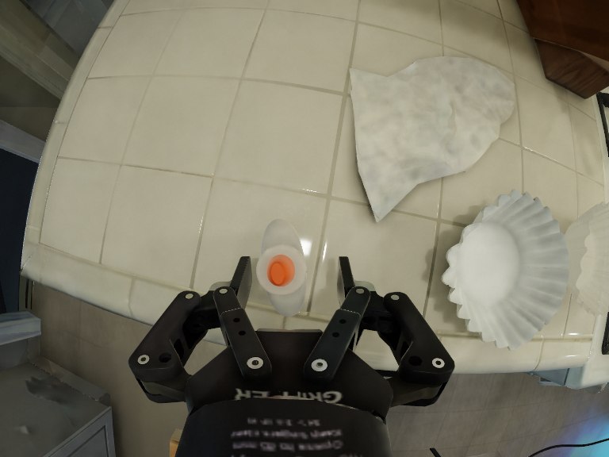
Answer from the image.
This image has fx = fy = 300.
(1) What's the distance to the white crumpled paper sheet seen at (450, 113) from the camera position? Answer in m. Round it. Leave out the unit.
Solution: 0.27
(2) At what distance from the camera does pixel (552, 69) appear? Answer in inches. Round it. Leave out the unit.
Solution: 11
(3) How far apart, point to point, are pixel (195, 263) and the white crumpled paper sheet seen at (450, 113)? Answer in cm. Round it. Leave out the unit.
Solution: 30
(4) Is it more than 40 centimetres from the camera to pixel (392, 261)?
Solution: no
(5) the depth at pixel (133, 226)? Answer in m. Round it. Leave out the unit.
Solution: 0.27
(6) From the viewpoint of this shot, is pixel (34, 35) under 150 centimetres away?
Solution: yes
